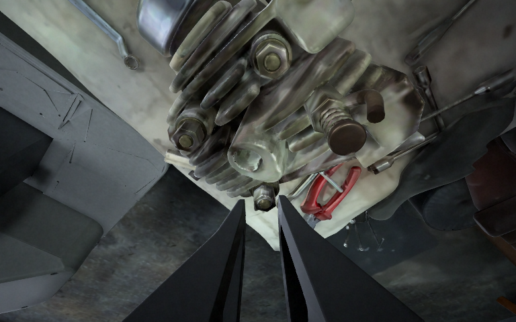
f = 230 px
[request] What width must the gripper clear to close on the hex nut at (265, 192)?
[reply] That'd be about 1.1 cm.
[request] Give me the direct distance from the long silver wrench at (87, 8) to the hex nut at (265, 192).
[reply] I get 29.8 cm.
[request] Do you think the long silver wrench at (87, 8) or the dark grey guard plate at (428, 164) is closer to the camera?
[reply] That would be the long silver wrench.
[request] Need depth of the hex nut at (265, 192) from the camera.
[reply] The camera is 11.7 cm from the hex nut at (265, 192).
